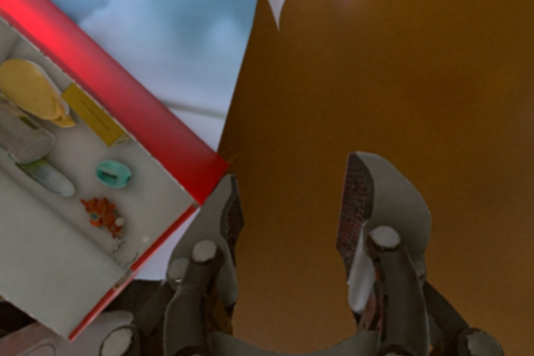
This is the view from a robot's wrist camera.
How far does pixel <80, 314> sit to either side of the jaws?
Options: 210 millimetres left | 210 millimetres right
210 millimetres left
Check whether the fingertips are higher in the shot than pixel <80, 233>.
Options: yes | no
yes
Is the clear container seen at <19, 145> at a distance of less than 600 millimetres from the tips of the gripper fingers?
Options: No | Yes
Yes
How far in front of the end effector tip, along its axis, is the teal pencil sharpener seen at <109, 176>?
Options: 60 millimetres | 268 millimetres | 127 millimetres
127 millimetres
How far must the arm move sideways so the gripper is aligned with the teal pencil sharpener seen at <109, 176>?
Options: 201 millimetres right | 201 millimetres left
201 millimetres left
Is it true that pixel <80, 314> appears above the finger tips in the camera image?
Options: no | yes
no
